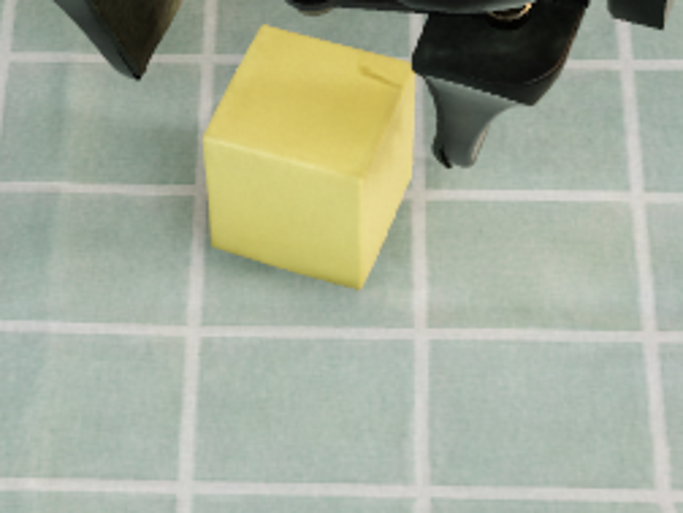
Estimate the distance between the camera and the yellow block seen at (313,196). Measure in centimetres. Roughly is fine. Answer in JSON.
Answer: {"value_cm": 50}
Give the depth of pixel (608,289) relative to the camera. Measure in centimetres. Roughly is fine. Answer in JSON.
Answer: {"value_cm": 52}
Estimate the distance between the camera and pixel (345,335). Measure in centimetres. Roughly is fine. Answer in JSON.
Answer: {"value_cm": 51}
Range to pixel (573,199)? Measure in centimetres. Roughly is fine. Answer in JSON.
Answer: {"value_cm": 54}
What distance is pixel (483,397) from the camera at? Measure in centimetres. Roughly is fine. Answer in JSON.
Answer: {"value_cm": 50}
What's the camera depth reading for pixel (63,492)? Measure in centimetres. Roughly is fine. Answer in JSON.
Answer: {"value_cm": 49}
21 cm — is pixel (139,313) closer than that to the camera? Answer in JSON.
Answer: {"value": false}
